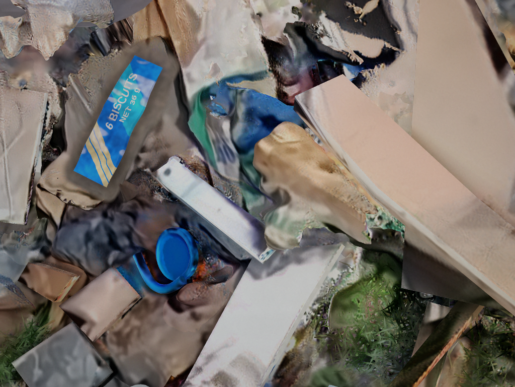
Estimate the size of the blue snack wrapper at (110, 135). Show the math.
Real size ≈ 15.4 cm
Endpoints: (90, 179), (146, 61)
Apparent size = √((146 − 90)² + (179 − 61)²) = 131 px
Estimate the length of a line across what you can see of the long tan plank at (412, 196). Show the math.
Real size ≈ 7.3 cm
Endpoints: (395, 217), (441, 164)
Apparent size = √((441 − 395)² + (217 − 164)²) = 70 px
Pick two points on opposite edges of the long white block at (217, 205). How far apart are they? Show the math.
Real size ≈ 3.4 cm
Endpoints: (206, 220), (225, 196)
Apparent size = √((225 − 206)² + (220 − 196)²) = 31 px
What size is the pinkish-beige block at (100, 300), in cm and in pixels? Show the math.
Real size ≈ 7.6 cm
Endpoints: (75, 324), (125, 278)
Apparent size = √((125 − 75)² + (324 − 278)²) = 68 px
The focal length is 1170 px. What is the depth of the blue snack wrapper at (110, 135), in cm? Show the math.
Depth = focal length × real size / apparent size = 1170 × 15.4 / 131 = 137.5 cm
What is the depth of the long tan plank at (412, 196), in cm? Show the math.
Depth = focal length × real size / apparent size = 1170 × 7.3 / 70 = 122.0 cm
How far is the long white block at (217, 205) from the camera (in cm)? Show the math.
Depth = focal length × real size / apparent size = 1170 × 3.4 / 31 = 128.3 cm
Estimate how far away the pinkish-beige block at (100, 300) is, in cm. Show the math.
Depth = focal length × real size / apparent size = 1170 × 7.6 / 68 = 130.8 cm
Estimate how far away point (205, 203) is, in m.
1.295
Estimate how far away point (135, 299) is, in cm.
133.8
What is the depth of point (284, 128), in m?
1.262
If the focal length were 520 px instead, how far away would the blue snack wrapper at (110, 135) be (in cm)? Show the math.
Depth = focal length × real size / apparent size = 520 × 15.4 / 131 = 61.1 cm
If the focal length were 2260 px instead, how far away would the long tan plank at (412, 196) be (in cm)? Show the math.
Depth = focal length × real size / apparent size = 2260 × 7.3 / 70 = 235.7 cm
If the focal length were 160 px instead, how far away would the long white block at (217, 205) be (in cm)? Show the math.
Depth = focal length × real size / apparent size = 160 × 3.4 / 31 = 17.5 cm
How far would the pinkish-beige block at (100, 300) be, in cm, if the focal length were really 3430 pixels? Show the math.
Depth = focal length × real size / apparent size = 3430 × 7.6 / 68 = 383.4 cm
